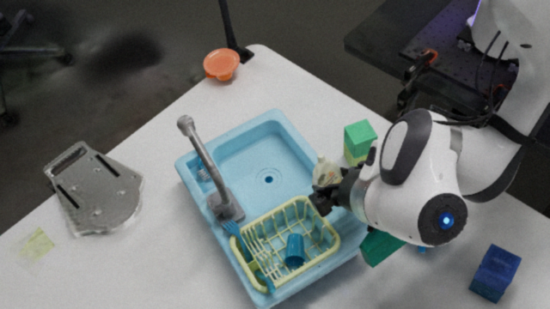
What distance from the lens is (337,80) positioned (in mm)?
2294

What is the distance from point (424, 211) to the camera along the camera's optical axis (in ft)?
1.971

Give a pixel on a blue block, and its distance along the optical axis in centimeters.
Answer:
[498, 269], 85.9 centimeters

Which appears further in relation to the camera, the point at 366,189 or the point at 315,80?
the point at 315,80

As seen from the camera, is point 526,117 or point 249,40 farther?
point 249,40

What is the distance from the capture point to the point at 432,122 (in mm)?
639

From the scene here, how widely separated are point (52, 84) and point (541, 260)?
7.497 ft

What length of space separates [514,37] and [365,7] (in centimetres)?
209.5

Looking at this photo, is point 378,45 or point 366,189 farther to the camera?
point 378,45

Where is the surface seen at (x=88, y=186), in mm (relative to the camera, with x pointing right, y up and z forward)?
(-434, -75, 1156)

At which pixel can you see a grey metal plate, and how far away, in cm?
(94, 203), 112.7 cm

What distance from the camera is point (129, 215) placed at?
1.099m

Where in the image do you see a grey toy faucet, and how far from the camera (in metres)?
[220,207], 0.940 metres

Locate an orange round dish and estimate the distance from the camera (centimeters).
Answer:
(229, 63), 131.2 centimeters

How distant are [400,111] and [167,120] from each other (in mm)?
581

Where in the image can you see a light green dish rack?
(256, 284)

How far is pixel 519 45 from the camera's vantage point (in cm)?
57.9

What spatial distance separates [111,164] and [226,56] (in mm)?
412

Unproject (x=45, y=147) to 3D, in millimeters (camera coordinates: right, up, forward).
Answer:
(-1033, 33, 2245)

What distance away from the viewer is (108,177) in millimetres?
1166

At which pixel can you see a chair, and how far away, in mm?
(4, 31), 2191 mm

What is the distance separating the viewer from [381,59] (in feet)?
3.836

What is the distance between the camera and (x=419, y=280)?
0.971 metres
